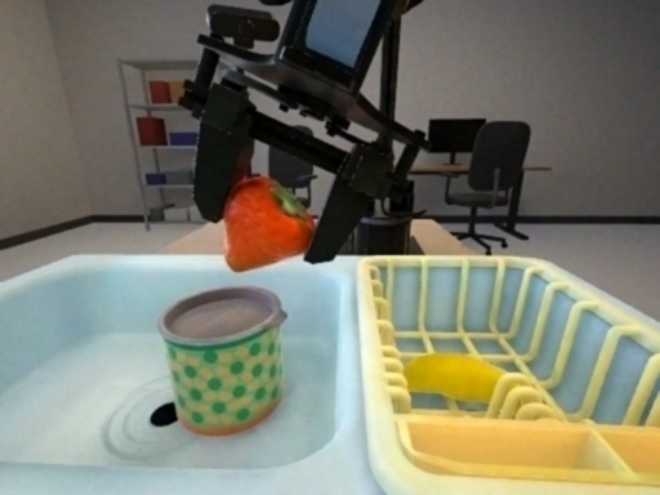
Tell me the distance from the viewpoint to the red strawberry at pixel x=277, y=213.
130 mm
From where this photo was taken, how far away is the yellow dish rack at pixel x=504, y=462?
102 mm
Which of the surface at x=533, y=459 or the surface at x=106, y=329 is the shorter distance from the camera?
the surface at x=533, y=459
